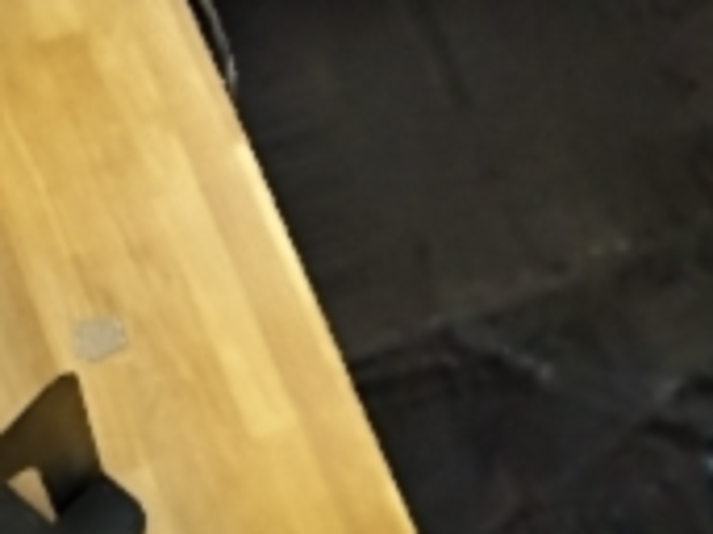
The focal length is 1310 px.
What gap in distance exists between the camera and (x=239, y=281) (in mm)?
714

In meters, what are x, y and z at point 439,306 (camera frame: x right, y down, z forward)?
(0.098, 0.047, 1.537)

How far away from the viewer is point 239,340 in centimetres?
69.9

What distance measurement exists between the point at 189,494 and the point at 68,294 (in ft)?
0.422

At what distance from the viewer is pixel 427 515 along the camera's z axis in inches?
56.24

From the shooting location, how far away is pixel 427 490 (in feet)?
4.726

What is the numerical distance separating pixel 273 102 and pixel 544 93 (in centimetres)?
34.7

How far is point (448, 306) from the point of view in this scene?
1538mm

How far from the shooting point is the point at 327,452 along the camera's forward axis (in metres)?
0.678

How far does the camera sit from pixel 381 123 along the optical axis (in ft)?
5.365

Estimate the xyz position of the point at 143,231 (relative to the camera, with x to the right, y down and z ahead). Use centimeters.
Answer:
(-11.7, -1.9, 72.0)

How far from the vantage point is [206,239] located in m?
0.722

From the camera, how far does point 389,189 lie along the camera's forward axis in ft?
5.237

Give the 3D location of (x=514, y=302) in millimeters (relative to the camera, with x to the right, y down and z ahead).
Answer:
(187, 42, 1549)

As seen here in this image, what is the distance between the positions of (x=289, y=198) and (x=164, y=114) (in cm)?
82.4
